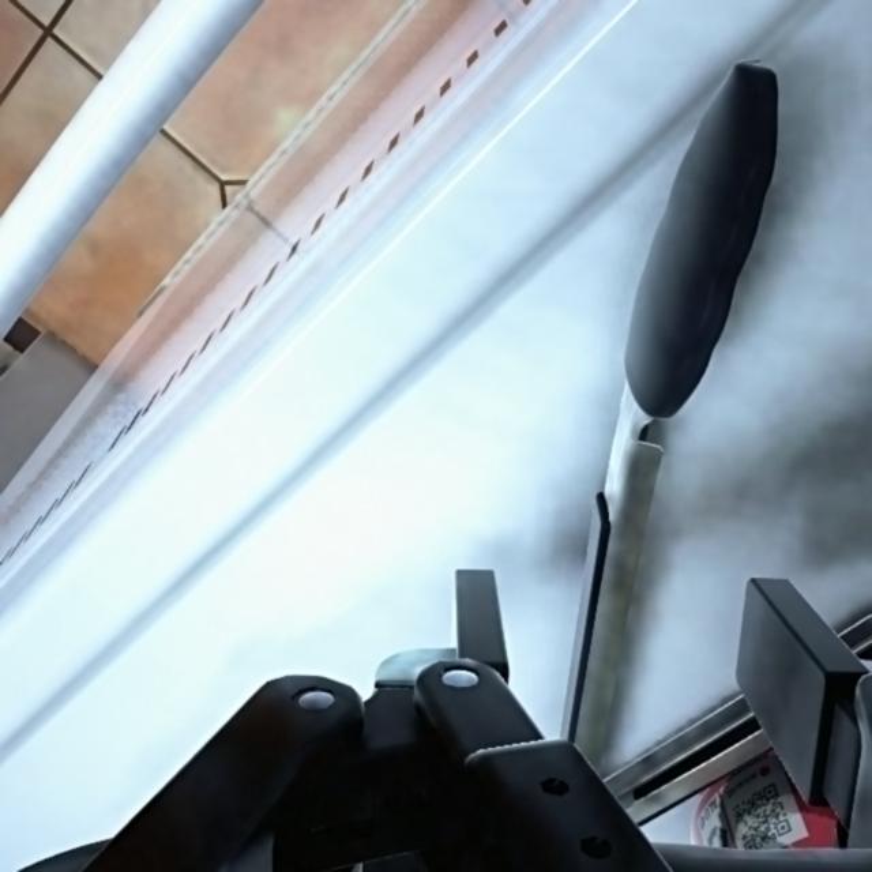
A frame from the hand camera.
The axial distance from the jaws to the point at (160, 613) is three centimetres.
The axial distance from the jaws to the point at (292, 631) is four centimetres.
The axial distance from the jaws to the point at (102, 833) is five centimetres.
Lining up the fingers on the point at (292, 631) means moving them seven centimetres left and two centimetres down.
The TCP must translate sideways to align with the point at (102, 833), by twelve centimetres left.
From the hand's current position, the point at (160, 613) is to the left.
